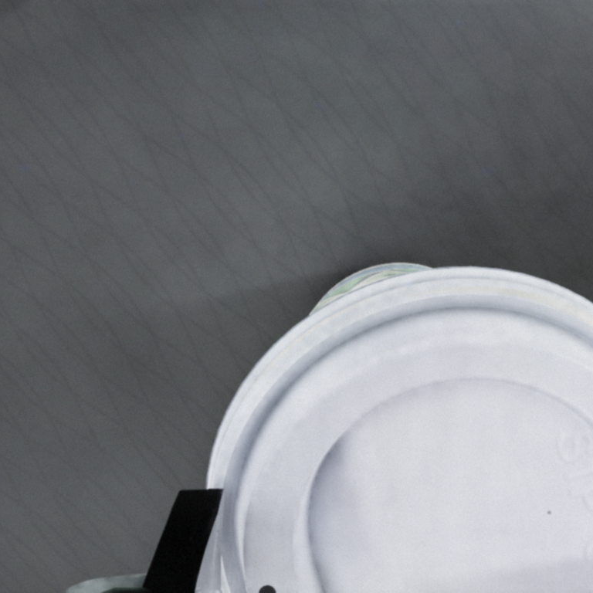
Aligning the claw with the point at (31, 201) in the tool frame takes 0.108 m to the left and 0.051 m up.
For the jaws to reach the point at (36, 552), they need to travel 0.113 m to the left, 0.061 m down and 0.108 m forward.
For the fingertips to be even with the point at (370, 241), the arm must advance 0.107 m.
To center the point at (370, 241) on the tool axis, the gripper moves 0.008 m to the left and 0.039 m up.
